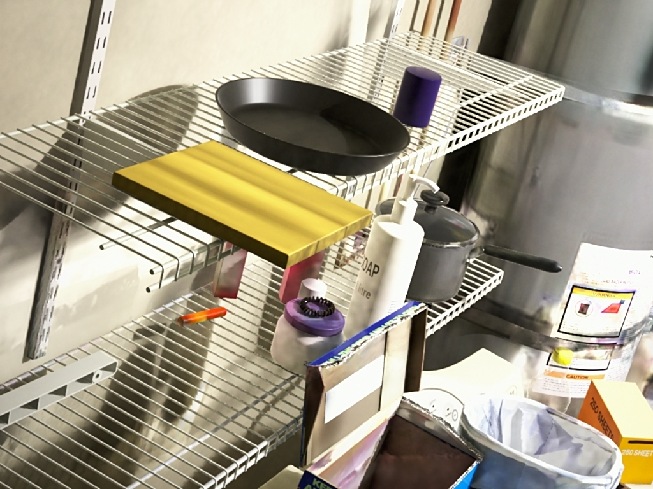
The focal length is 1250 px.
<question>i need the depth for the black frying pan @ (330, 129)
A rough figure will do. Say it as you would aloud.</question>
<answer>One hundred seventy centimetres.</answer>
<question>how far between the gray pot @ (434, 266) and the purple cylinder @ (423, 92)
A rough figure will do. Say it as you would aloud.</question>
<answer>Forty-three centimetres.</answer>
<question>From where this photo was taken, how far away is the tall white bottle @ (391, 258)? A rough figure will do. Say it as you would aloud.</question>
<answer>One hundred eighty-nine centimetres.</answer>
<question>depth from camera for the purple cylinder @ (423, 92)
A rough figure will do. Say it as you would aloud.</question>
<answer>One hundred seventy-eight centimetres.</answer>
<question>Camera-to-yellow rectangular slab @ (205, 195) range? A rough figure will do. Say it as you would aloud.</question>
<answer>One hundred thirty-five centimetres.</answer>
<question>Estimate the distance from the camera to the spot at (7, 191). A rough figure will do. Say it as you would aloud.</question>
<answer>One hundred fifty centimetres.</answer>
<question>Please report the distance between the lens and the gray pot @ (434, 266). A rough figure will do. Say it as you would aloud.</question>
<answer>Two hundred twelve centimetres.</answer>
